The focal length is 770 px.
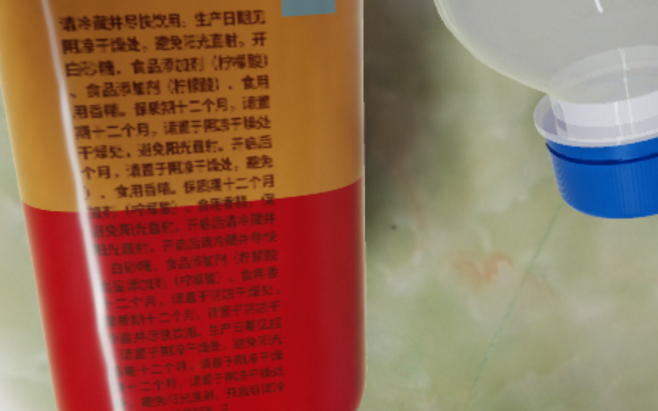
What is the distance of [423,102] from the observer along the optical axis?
0.555 ft

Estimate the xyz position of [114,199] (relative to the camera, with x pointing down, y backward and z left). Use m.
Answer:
(-0.001, -0.109, 0.030)

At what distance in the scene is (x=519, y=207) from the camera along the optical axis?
0.184 metres

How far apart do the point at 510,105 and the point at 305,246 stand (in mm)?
78

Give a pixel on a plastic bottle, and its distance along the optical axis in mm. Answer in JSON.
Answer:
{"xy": [201, 174], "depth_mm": 109}

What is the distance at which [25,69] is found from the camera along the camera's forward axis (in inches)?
4.06

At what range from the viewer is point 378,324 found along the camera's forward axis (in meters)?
0.190

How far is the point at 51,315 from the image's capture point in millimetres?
117

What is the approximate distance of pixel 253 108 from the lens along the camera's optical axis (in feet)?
0.352

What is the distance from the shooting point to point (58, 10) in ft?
0.326

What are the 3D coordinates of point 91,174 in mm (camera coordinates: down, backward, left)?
(-4, -107, 33)

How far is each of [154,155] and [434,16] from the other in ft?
0.260

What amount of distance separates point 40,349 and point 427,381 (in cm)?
9.6

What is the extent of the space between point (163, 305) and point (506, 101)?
0.095m

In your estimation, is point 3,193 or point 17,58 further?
point 3,193

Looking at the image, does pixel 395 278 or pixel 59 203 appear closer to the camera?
pixel 59 203

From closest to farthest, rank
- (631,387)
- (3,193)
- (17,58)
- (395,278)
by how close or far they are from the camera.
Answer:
1. (17,58)
2. (3,193)
3. (395,278)
4. (631,387)

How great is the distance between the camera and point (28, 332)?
17.5cm
